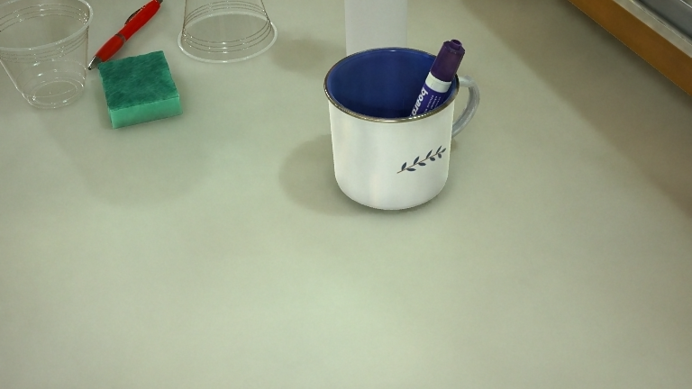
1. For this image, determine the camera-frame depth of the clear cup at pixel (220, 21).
around 83.4 cm
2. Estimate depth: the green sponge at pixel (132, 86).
around 78.7 cm
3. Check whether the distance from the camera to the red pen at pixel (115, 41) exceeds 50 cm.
yes
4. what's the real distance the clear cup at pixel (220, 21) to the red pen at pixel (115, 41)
around 10.7 cm
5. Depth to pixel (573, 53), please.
around 84.4 cm
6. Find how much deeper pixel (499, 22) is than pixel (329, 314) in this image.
around 28.8 cm
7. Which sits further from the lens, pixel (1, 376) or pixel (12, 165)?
pixel (12, 165)
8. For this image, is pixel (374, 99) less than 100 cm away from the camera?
yes
